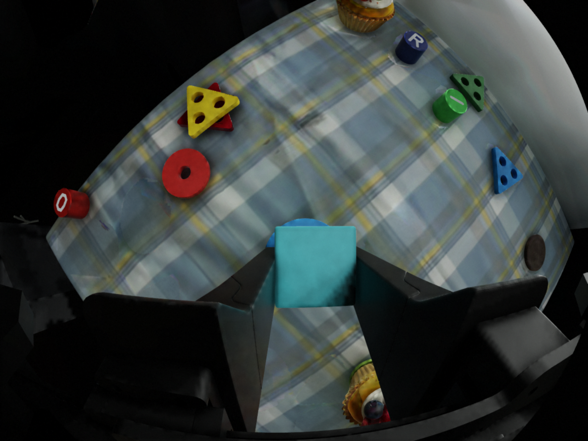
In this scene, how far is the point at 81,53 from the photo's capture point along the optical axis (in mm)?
347

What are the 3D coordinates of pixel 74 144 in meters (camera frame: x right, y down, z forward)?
(-1.070, -0.368, 0.950)

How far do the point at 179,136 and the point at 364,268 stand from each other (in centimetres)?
21.0

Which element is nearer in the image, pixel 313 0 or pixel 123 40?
pixel 123 40

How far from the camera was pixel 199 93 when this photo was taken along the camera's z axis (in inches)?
8.47

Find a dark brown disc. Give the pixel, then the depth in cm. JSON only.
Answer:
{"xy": [537, 253], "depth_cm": 22.8}

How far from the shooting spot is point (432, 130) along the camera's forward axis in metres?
0.236

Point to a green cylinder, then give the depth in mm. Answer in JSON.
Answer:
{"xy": [445, 107], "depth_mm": 215}

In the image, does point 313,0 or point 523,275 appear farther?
point 313,0

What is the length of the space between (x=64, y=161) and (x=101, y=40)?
3.116 feet

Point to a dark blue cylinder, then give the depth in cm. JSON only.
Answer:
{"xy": [415, 48], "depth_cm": 21.1}

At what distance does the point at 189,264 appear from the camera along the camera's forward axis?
217 mm

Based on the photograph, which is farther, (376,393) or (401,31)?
(401,31)

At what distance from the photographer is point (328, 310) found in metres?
0.220

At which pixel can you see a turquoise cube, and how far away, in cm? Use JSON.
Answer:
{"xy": [313, 255], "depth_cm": 9.5}

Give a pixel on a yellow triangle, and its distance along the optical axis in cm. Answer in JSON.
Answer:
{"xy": [206, 105], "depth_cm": 21.0}

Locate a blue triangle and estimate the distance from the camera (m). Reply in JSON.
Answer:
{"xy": [508, 183], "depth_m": 0.227}

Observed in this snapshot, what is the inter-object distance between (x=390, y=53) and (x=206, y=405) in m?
0.321

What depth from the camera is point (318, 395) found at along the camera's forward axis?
215mm

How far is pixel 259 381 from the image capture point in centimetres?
7.0

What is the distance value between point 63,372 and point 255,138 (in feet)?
5.308

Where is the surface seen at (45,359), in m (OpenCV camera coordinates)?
(-1.375, 0.769, 0.866)

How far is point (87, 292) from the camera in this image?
0.210 m
